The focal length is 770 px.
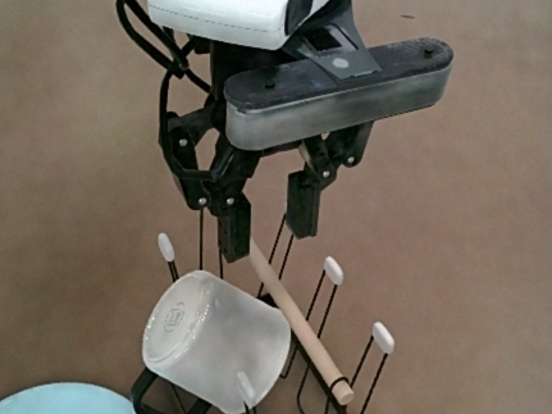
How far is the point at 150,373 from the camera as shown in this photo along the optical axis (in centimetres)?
60.0

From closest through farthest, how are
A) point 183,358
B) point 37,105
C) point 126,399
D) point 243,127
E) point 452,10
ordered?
point 243,127
point 183,358
point 126,399
point 37,105
point 452,10

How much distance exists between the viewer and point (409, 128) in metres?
1.038

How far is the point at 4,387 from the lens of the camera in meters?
0.713

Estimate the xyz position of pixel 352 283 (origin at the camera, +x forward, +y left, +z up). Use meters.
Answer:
(0.820, -0.082, -0.082)

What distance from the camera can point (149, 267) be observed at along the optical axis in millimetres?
829

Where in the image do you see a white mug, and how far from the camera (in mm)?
[183, 350], 564 mm

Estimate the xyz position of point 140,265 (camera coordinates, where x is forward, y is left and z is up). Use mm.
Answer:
(830, 144, -62)

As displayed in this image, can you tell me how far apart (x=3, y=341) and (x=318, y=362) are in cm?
37.0

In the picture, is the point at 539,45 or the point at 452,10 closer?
the point at 539,45

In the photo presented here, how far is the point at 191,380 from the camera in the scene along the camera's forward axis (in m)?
0.581

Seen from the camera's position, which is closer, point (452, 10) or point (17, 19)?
point (17, 19)

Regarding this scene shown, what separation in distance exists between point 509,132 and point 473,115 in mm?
57

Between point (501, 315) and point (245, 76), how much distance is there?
0.537 meters

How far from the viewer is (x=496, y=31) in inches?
49.65

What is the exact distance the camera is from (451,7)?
4.335ft

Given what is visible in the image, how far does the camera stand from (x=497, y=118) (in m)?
1.066
